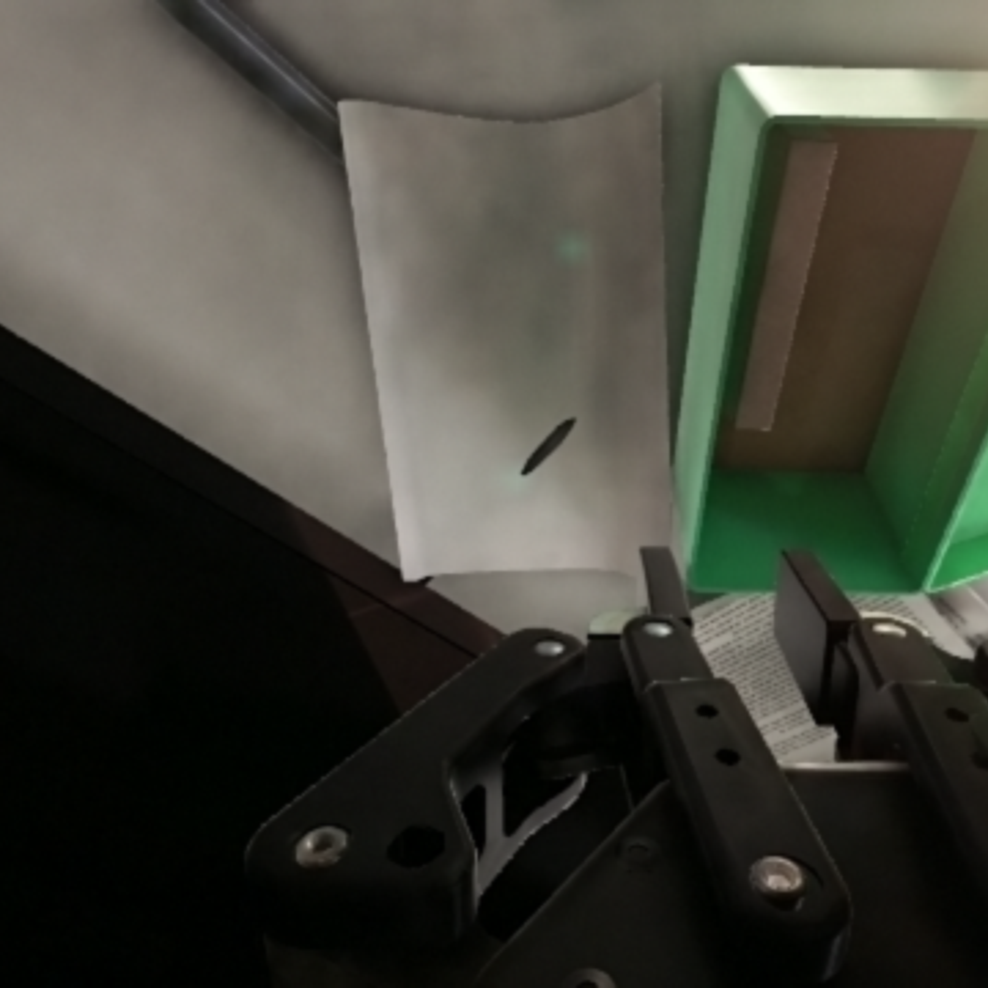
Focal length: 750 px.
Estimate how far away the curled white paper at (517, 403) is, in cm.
25.5
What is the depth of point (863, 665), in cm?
11.6
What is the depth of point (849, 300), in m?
0.241
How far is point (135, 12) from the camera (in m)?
0.195
